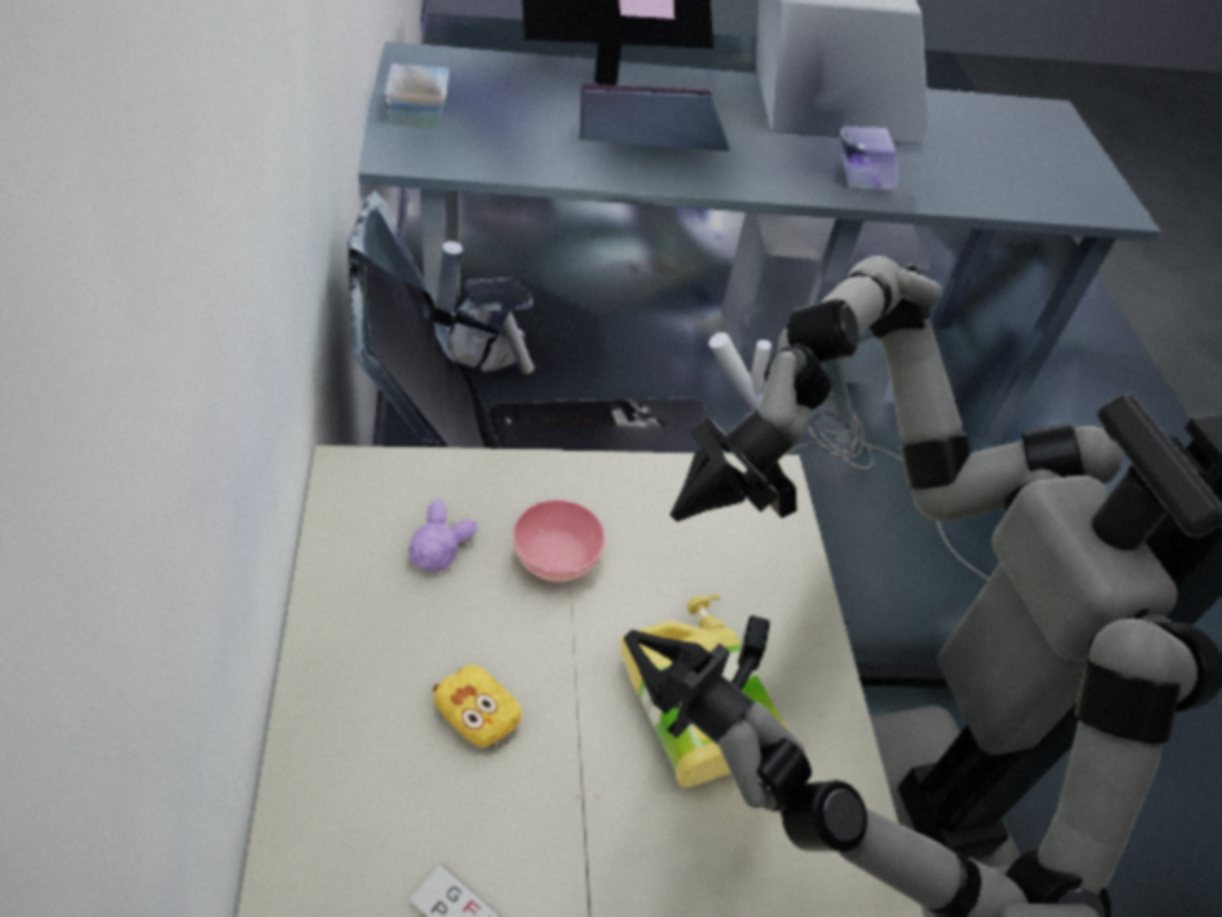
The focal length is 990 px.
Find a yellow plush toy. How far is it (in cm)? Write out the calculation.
Location: (466, 700)
Edges: (457, 729), (503, 686)
Span in pixels = √((503 - 457)² + (729 - 686)²) = 63 px
Real span ≈ 7.8 cm
Depth = focal length × real span / span in pixels = 990 × 7.8 / 63 = 122.6 cm
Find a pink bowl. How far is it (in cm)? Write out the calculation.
Location: (550, 554)
Edges: (514, 540), (605, 540)
Span in pixels = 605 - 514 = 91 px
Real span ≈ 13.3 cm
Depth = focal length × real span / span in pixels = 990 × 13.3 / 91 = 144.7 cm
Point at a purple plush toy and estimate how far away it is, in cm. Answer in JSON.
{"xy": [440, 549], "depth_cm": 139.7}
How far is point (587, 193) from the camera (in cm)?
213.5
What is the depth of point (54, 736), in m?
0.620
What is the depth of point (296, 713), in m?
1.253
